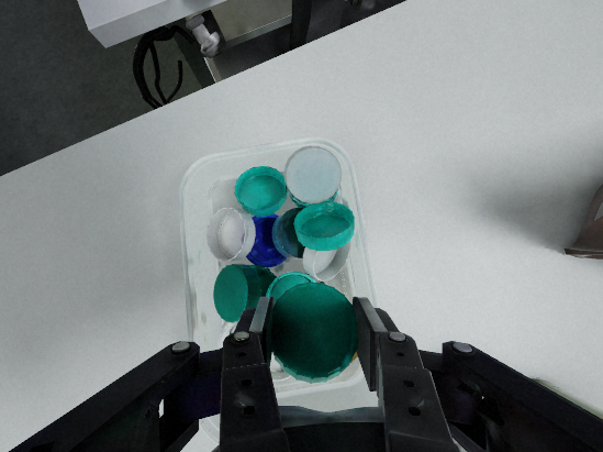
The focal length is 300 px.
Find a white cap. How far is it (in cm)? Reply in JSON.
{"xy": [237, 243], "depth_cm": 22.7}
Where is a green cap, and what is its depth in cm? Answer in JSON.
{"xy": [328, 233], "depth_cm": 20.4}
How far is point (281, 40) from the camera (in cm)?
82.6
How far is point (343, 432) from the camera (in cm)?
6.5
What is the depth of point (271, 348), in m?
0.130
